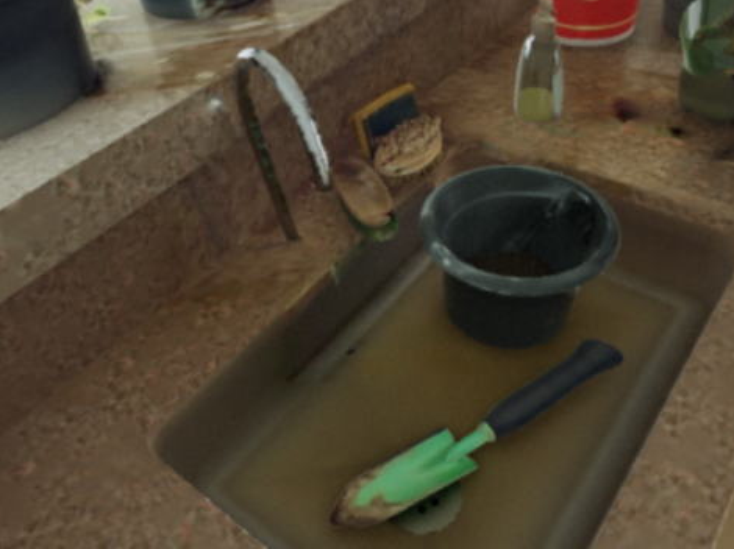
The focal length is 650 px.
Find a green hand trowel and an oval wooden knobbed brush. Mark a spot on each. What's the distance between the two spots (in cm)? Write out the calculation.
Green hand trowel: at (538, 395), depth ≈ 65.2 cm
Oval wooden knobbed brush: at (420, 150), depth ≈ 77.9 cm
Difference across the image ≈ 28.8 cm
Depth difference = 77.9 - 65.2 = 12.7 cm
Distance = √(difference across the image² + depth difference²) = √(28.8² + 12.7²) = 31.5 cm
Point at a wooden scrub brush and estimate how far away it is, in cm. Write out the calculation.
Location: (355, 186)
Opposite edges: (343, 209), (387, 187)
Apparent size = √((387 - 343)² + (209 - 187)²) = 49 px
True size ≈ 5.9 cm
Distance = focal length × true size / apparent size = 650 × 5.9 / 49 = 78.3 cm
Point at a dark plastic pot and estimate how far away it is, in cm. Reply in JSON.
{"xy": [511, 220], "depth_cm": 80.0}
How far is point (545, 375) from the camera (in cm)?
66.7
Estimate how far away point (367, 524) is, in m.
0.59
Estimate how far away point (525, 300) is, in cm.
67.8
